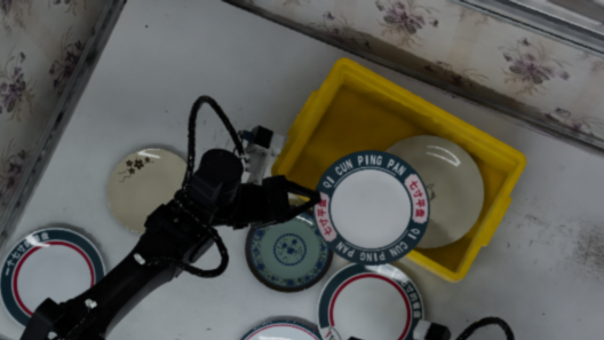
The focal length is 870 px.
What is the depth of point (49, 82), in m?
1.572
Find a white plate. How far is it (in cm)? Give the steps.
Pixel: (380, 190)
Endpoints: (312, 207), (429, 207)
Span in the image = 429 − 312 = 117 px
Actual span ≈ 18.3 cm
Depth = focal length × actual span / span in the image = 870 × 18.3 / 117 = 136.1 cm
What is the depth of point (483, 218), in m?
1.526
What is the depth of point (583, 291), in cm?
150.7
